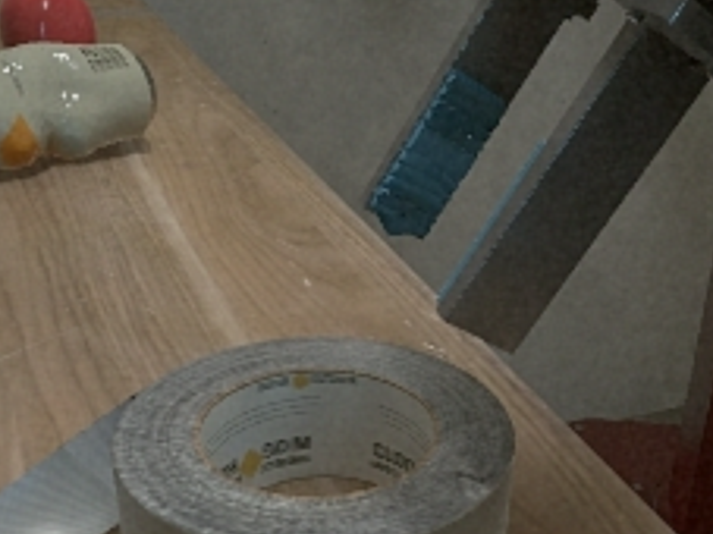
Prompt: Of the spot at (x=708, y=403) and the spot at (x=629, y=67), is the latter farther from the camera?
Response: No

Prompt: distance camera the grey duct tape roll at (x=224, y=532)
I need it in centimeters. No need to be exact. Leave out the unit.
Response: 28

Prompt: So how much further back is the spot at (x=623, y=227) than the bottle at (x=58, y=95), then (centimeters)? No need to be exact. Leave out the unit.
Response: 115

